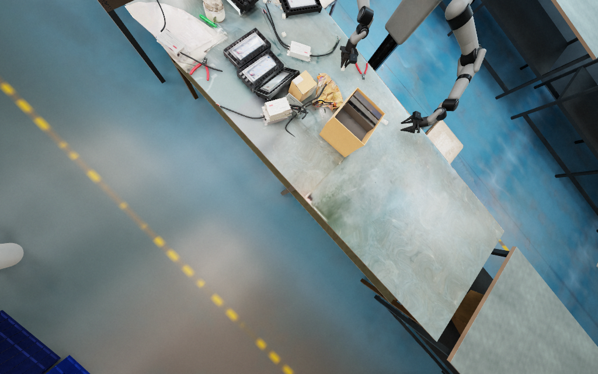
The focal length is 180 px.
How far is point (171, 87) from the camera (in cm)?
172.8
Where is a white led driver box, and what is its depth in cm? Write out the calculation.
Position in the image: (302, 51)
Edge pixels: (287, 47), (311, 54)
Apparent size = √((311 - 287)² + (54 - 47)²) = 25 px
Actual size ≈ 15.4 cm
Depth = focal length × actual size / apparent size = 180 × 15.4 / 25 = 110.9 cm
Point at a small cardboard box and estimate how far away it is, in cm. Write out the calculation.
Position in the image: (304, 83)
Edge pixels: (292, 95), (312, 77)
Apparent size = √((312 - 292)² + (95 - 77)²) = 27 px
Actual size ≈ 14.8 cm
Depth = focal length × actual size / apparent size = 180 × 14.8 / 27 = 98.7 cm
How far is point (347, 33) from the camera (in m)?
2.259
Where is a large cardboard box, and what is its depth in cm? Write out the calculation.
Position in the image: (336, 130)
Edge pixels: (337, 109), (368, 138)
Apparent size = √((368 - 337)² + (138 - 109)²) = 42 px
Actual size ≈ 22.1 cm
Depth = focal length × actual size / apparent size = 180 × 22.1 / 42 = 94.7 cm
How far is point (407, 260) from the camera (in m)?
1.145
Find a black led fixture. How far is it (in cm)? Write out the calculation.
Position in the image: (236, 52)
Edge pixels: (229, 61), (264, 36)
Apparent size = √((264 - 229)² + (61 - 36)²) = 43 px
Actual size ≈ 26.2 cm
Depth = focal length × actual size / apparent size = 180 × 26.2 / 43 = 109.7 cm
